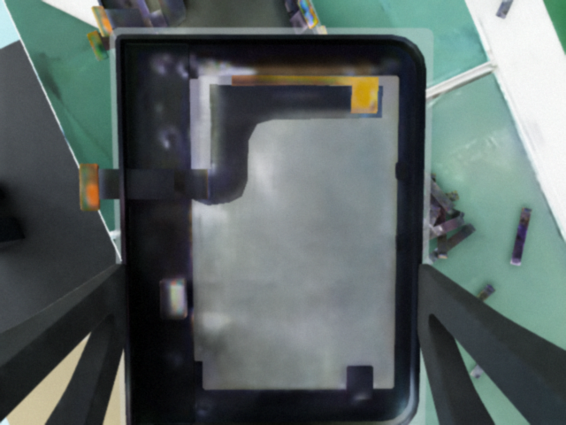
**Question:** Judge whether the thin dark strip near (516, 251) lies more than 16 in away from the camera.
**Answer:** No

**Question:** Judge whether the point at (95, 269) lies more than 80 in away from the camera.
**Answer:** No

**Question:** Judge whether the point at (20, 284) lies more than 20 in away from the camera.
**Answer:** Yes

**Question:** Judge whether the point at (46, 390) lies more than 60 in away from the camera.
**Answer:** No

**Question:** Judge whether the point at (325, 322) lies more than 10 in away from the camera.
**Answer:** No

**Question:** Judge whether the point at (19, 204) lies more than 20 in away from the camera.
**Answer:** Yes

